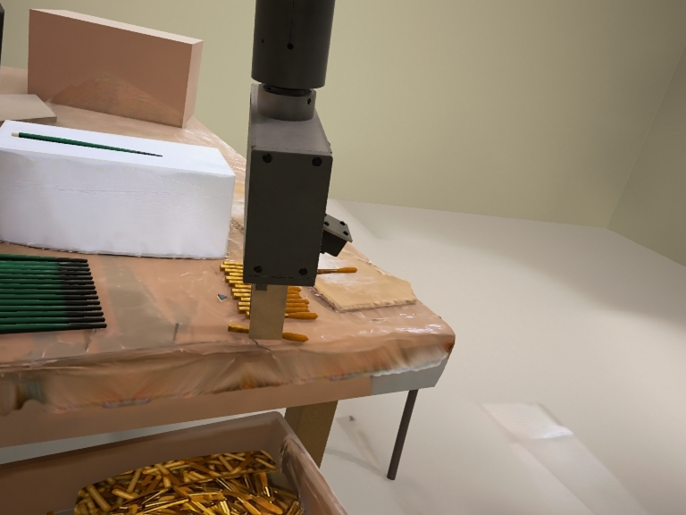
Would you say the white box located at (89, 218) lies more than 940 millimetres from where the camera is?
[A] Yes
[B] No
B

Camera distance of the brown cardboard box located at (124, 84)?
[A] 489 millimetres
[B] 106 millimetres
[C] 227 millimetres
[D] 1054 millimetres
D

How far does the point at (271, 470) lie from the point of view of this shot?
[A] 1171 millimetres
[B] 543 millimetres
B

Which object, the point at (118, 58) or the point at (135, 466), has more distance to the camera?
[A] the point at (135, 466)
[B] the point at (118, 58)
B

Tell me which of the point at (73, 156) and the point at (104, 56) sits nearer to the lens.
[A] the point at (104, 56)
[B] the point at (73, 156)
B

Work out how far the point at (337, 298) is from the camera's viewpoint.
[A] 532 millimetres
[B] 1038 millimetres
A

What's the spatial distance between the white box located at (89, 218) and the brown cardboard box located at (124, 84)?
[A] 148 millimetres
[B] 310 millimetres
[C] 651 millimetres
C

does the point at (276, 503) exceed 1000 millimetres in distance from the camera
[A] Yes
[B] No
B

